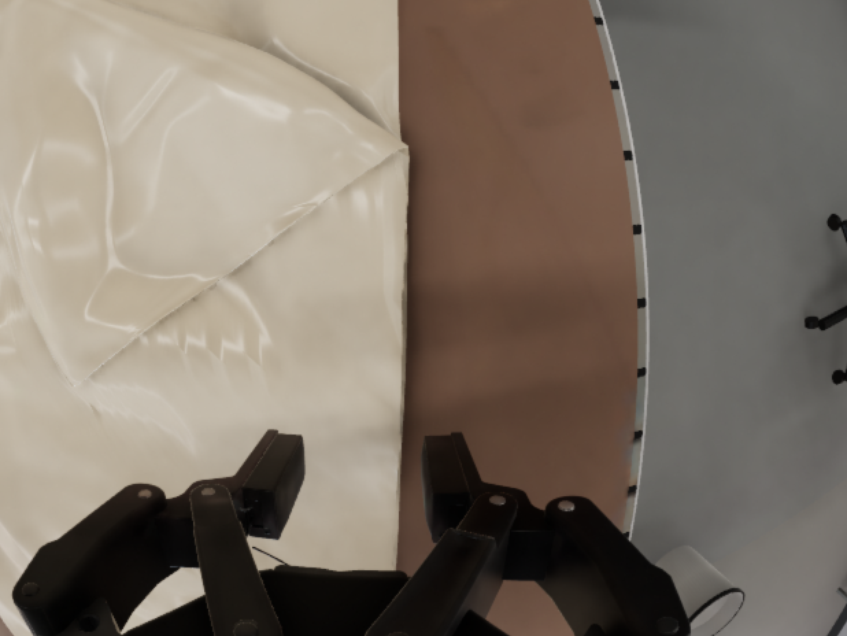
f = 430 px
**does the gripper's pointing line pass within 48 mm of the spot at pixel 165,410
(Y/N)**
N

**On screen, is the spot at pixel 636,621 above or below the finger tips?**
below

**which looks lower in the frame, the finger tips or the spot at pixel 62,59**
the finger tips

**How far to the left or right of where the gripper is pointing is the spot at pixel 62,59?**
174 mm to the left

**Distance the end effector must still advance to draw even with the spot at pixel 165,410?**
33 mm

